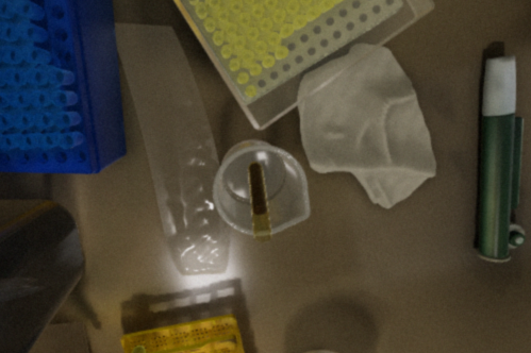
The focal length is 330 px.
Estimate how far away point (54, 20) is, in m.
0.194
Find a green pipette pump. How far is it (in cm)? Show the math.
Pixel: (499, 199)
Edges: (499, 261), (509, 55)
Span in the image = √((509 - 499)² + (261 - 55)²) = 206 px
Physical span ≈ 16.4 cm
Distance from the camera = focal length · physical span / span in the image = 330 · 16.4 / 206 = 26.3 cm
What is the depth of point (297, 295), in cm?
30.7
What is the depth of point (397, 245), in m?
0.297
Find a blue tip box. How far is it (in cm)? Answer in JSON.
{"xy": [49, 53], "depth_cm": 19.7}
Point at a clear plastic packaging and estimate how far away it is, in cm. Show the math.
Pixel: (162, 99)
Edges: (147, 24), (211, 274)
Span in the image = √((211 - 147)² + (274 - 24)²) = 258 px
Physical span ≈ 21.4 cm
Distance from the camera = focal length · physical span / span in the image = 330 · 21.4 / 258 = 27.4 cm
